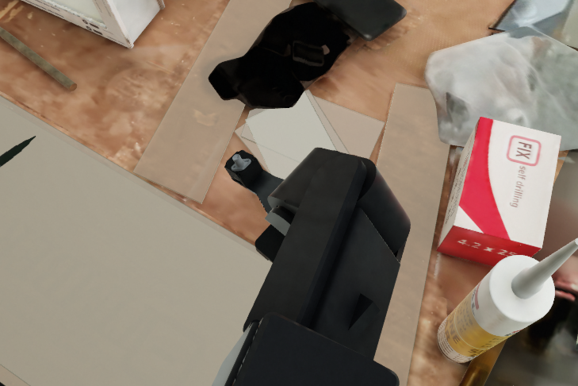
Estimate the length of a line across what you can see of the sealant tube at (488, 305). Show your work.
True span ~ 4.6 cm
Endpoints: (472, 289), (516, 333)
Span in the image = sqrt((516 - 472)**2 + (333 - 289)**2) = 62 px
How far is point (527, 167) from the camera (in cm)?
60.6
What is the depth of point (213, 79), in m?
0.74
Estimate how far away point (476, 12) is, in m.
0.81
